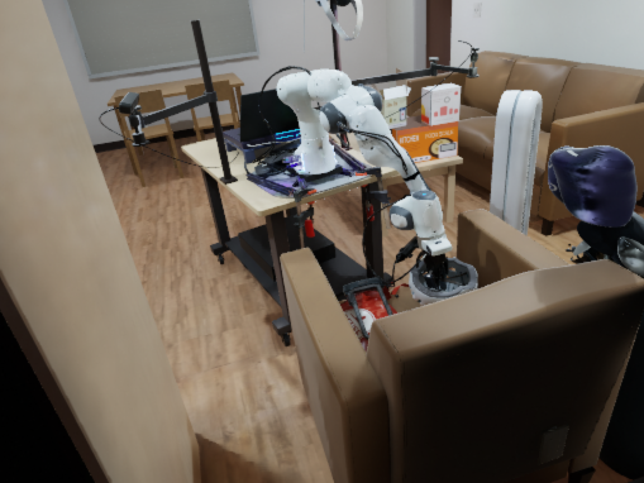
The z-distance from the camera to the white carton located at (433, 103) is 2.7 m.
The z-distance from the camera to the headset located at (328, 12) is 1.9 m.
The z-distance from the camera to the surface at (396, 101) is 2.7 m.
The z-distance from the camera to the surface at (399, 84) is 2.9 m.
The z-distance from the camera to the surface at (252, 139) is 2.2 m.
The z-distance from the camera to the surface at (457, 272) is 1.6 m.
